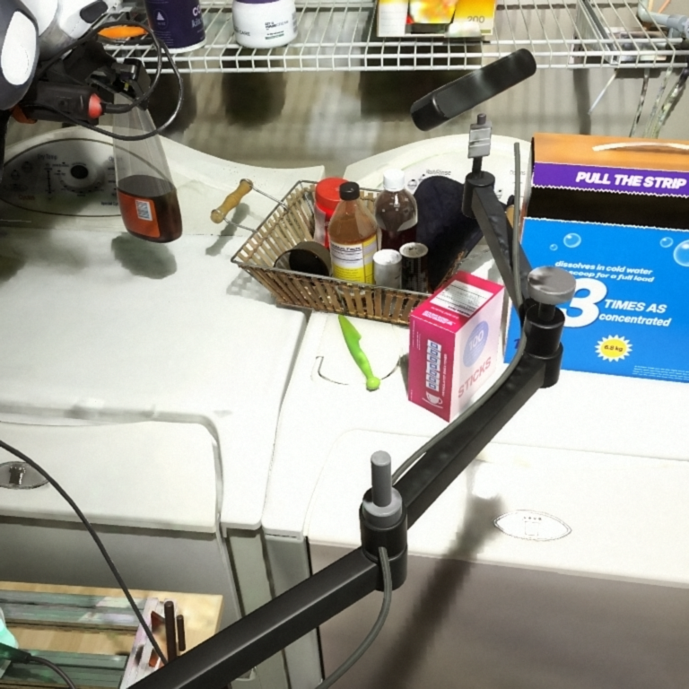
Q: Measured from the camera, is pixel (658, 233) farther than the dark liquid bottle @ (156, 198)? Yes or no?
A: no
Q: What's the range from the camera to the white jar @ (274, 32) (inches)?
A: 46.3 inches
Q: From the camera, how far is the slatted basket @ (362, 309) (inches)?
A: 43.9 inches
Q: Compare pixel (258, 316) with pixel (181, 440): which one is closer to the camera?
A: pixel (181, 440)
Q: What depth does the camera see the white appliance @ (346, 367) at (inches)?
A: 41.7 inches
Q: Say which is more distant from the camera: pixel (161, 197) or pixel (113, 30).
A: pixel (113, 30)
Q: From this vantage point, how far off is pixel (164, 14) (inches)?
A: 45.6 inches
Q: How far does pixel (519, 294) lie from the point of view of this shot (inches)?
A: 24.3 inches
